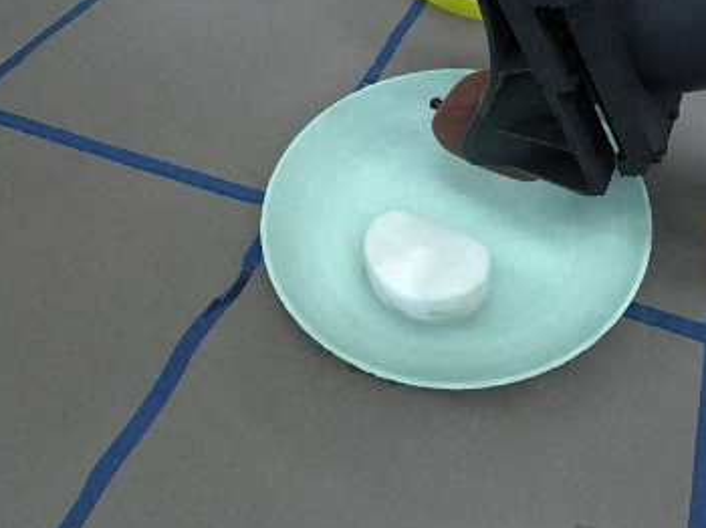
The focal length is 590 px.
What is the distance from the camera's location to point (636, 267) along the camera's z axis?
263 millimetres

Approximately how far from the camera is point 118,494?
0.922ft

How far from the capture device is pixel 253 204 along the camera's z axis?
1.147ft

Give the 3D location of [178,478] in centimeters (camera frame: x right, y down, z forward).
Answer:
(-6.9, 8.7, 28.0)

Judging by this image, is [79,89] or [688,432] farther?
[79,89]

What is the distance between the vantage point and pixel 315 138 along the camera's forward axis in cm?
33.7

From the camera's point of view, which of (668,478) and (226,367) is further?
(226,367)

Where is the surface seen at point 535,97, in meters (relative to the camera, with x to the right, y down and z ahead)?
(0.071, -0.064, 0.213)

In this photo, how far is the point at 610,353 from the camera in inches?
10.74

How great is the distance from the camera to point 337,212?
33.0 centimetres

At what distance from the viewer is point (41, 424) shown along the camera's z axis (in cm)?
30.3

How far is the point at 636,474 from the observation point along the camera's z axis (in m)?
0.25

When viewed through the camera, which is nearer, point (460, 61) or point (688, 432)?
point (688, 432)

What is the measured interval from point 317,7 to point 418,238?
25.6 centimetres

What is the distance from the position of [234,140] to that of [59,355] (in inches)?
5.79

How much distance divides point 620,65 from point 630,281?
12.7cm

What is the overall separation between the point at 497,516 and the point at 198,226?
21.3cm
